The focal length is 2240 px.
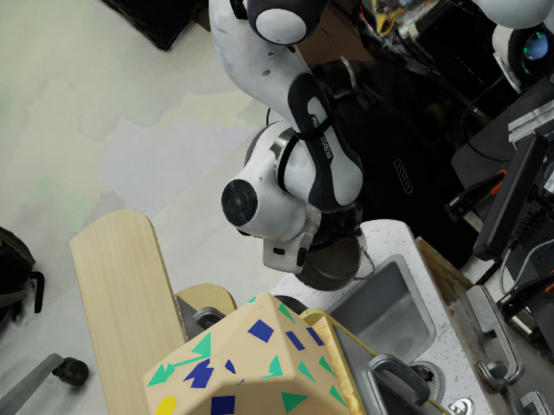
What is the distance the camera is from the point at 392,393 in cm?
294.7

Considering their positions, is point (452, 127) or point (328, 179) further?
point (452, 127)

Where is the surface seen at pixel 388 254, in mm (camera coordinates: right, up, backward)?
(184, -77, -3716)

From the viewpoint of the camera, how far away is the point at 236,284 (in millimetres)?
5037

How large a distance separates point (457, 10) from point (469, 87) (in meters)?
0.176

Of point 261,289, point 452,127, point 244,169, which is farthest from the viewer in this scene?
point 261,289

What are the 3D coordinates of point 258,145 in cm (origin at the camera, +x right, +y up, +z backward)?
(-2.8, 9.4, -337.8)

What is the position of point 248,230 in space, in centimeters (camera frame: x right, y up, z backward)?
(-4.3, -3.4, -336.0)

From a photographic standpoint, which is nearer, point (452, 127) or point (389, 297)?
point (389, 297)

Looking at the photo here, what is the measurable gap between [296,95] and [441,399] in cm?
54.5

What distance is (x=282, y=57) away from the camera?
318.6cm

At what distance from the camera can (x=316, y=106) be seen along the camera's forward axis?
10.610 feet

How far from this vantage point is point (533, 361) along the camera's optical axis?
3.799 metres

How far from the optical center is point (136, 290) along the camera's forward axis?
335.6 centimetres

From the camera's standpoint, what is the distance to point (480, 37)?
4384 millimetres

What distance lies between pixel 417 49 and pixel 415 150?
0.213 meters

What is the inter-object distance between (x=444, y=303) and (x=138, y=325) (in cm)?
54.8

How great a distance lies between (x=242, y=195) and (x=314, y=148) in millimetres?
148

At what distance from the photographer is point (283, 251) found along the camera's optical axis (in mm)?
3461

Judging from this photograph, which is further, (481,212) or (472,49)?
(472,49)

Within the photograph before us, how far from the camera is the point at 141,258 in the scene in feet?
11.143

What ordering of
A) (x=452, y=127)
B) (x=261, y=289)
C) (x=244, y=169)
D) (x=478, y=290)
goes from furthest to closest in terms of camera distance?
(x=261, y=289) > (x=452, y=127) > (x=478, y=290) > (x=244, y=169)

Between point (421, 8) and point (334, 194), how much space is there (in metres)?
1.056
